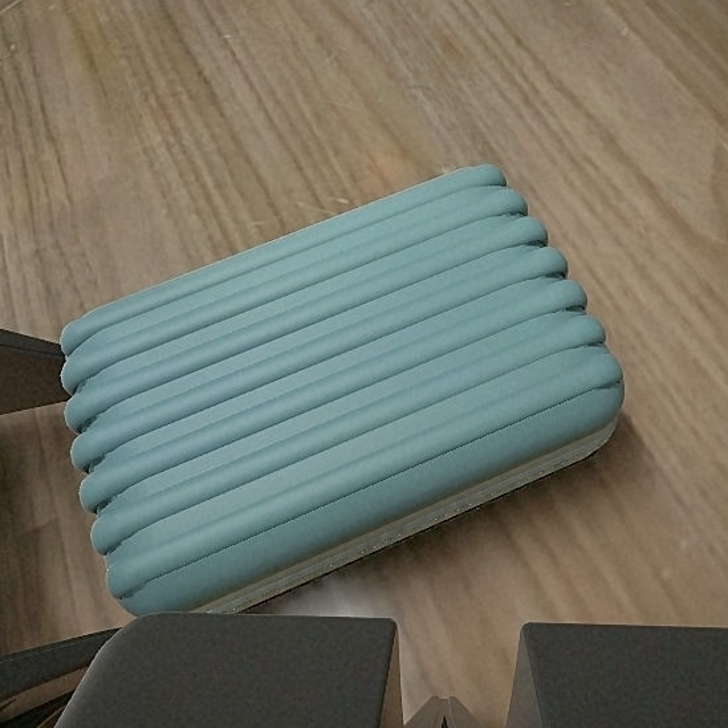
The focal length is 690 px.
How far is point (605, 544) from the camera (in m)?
0.17
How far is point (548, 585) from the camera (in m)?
0.17
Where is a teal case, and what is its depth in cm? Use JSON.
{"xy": [279, 439], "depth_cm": 14.1}
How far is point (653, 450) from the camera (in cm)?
18.1
